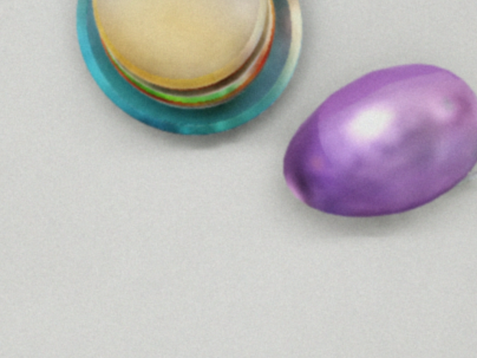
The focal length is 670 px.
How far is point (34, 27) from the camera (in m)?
0.313
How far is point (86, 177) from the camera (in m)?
0.318
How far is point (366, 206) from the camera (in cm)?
27.1
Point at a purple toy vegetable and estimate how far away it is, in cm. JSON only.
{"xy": [394, 128], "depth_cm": 24.7}
